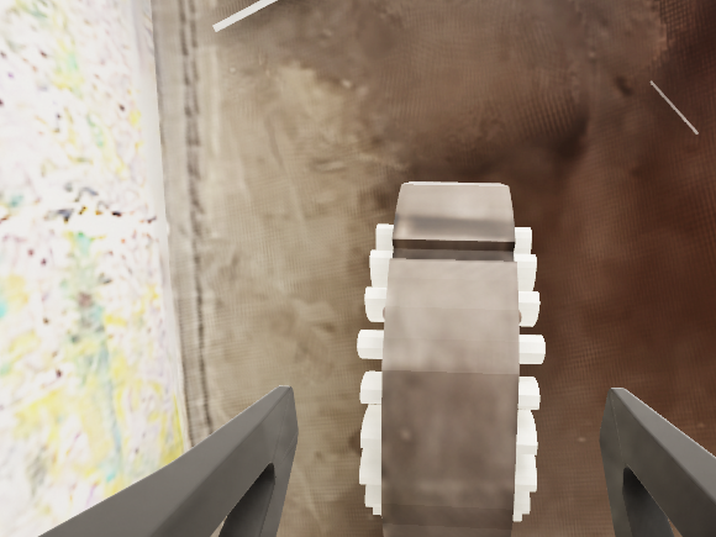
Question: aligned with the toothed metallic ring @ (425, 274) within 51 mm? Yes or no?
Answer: Yes

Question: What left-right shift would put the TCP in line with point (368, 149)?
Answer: Left: 3.2 cm

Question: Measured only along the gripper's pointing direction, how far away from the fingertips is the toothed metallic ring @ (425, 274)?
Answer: ~1.2 cm

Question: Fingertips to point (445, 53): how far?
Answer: ~13.0 cm

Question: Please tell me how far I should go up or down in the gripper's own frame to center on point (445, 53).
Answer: Up: 5.6 cm

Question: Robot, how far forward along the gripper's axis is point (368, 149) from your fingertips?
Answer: ~10.6 cm

